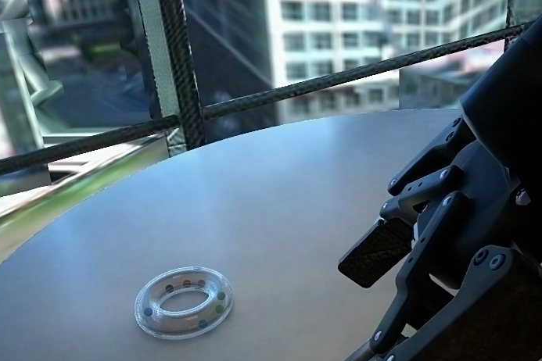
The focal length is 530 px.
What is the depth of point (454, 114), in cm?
83.3
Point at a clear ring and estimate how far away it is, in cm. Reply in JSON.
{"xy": [218, 287], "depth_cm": 44.5}
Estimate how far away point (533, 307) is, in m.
0.149
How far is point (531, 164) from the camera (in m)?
0.169
